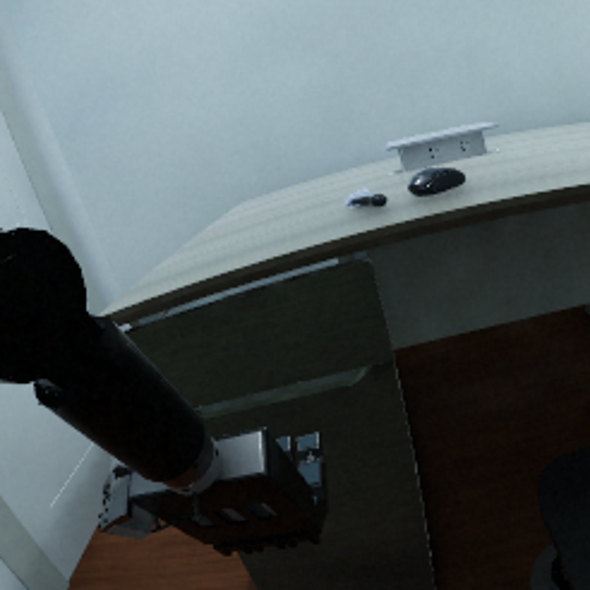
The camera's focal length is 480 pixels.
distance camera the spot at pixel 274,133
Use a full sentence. The spot at pixel 274,133 lies at roughly 1.78m from the camera.
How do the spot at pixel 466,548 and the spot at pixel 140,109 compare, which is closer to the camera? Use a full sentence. Of the spot at pixel 466,548 and the spot at pixel 140,109, the one in front from the camera's view is the spot at pixel 466,548.
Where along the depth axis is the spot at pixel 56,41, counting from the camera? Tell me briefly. The spot at pixel 56,41 sits 1.67m from the camera.
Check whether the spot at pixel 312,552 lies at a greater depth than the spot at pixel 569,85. no
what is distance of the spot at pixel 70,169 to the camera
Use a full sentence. The spot at pixel 70,169 has a depth from the camera of 1.85m.
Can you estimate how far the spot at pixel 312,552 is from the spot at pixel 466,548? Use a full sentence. In the real scene, the spot at pixel 466,548 and the spot at pixel 312,552 are separated by 0.39m, point to point.
